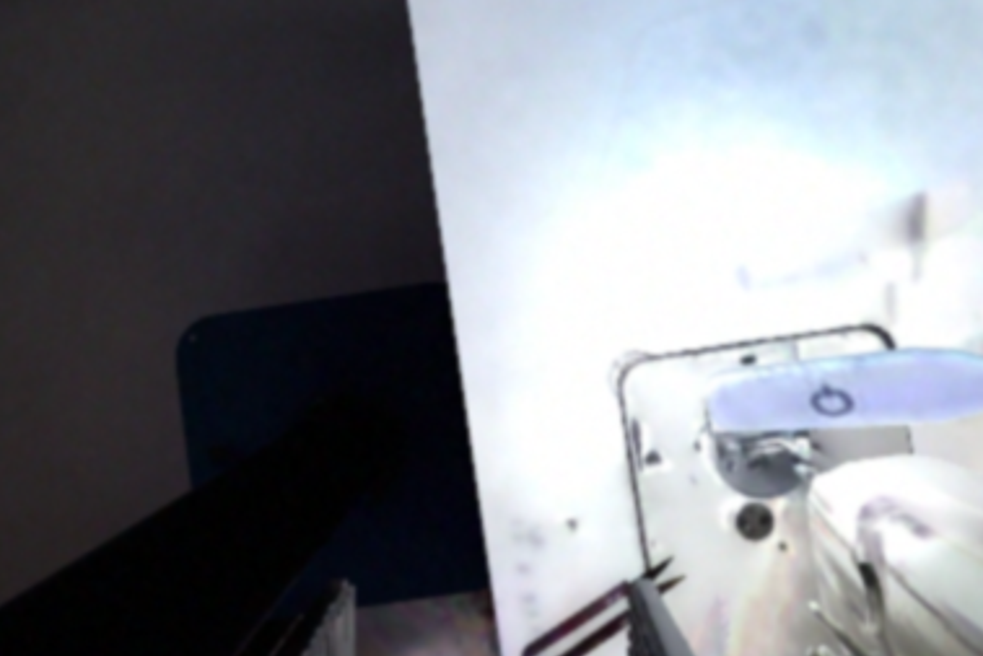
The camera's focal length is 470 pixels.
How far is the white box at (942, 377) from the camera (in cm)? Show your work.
Physical size ≈ 2.2 cm
Endpoints: (942, 422), (943, 347)
Size in pixels = √((943 − 942)² + (422 − 347)²) = 75 px
Depth = focal length × physical size / size in pixels = 470 × 2.2 / 75 = 13.8 cm
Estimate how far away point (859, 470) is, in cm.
20.5
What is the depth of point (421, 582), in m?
0.800
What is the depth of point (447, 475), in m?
0.804
